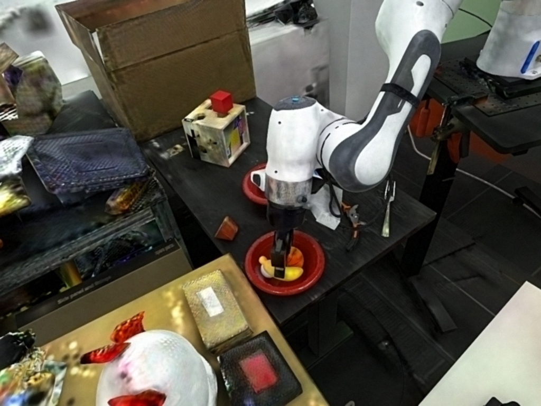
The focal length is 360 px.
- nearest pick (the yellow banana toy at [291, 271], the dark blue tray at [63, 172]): the yellow banana toy
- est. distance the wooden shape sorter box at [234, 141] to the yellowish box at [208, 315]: 61.5cm
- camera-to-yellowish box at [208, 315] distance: 70.8cm
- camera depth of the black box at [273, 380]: 60.4cm
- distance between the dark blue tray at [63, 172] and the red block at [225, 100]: 47.9cm
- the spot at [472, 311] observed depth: 149.4cm
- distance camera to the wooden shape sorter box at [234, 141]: 116.4cm
